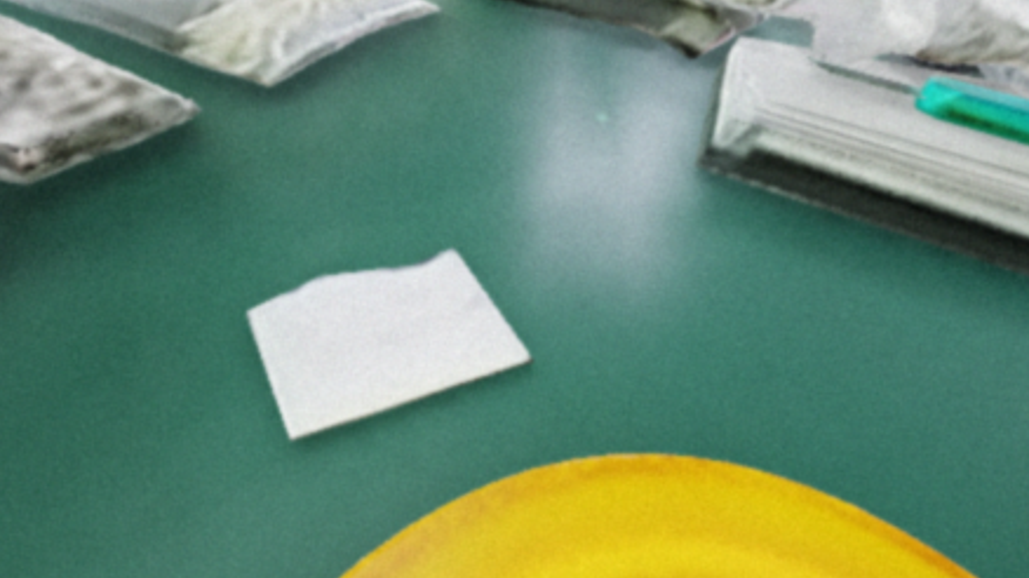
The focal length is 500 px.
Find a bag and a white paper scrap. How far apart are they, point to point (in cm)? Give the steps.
Bag: at (919, 12), depth ~ 24.7 cm
White paper scrap: at (405, 337), depth ~ 12.9 cm
Difference in the image plane ~ 27.3 cm
Depth difference = 24.7 - 12.9 = 11.8 cm
Distance = sqrt(difference in the image plane**2 + depth difference**2) = sqrt(27.3**2 + 11.8**2) = 29.7 cm
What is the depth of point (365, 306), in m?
0.135
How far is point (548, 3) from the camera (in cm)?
34.4
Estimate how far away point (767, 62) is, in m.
0.263
